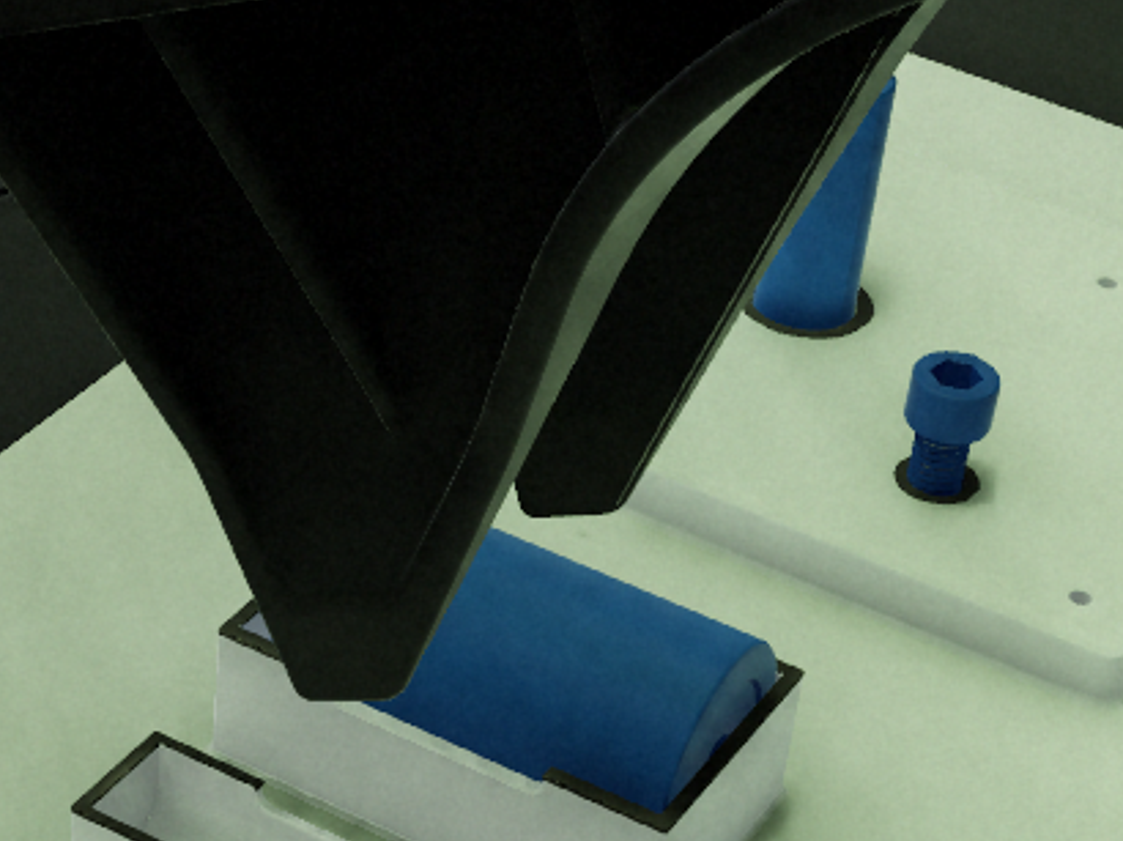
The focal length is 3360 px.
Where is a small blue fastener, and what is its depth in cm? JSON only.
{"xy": [940, 379], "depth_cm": 48.9}
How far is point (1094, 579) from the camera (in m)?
0.48
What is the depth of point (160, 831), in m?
0.43
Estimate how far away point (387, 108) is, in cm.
29.3
